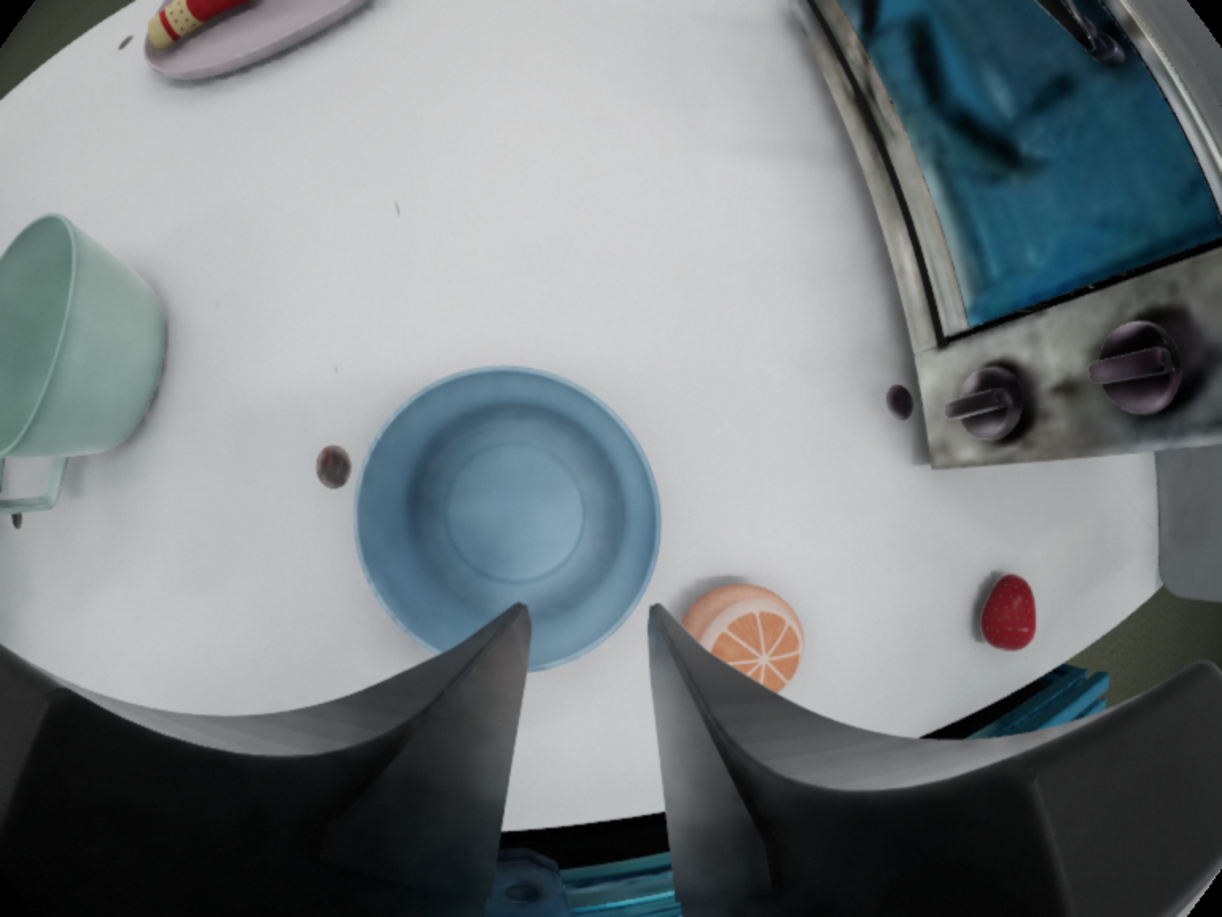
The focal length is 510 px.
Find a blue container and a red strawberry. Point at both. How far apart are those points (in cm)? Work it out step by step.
Blue container: pixel (517, 521), depth ≈ 22.0 cm
Red strawberry: pixel (1015, 621), depth ≈ 22.4 cm
Gap across the image ≈ 29.1 cm
Depth gap = 22.4 − 22.0 = 0.4 cm
Total distance = √(gap across the image² + depth gap²) = √(29.1² + 0.4²) = 29.1 cm
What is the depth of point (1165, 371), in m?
0.09
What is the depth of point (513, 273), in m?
0.23
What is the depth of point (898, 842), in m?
0.02
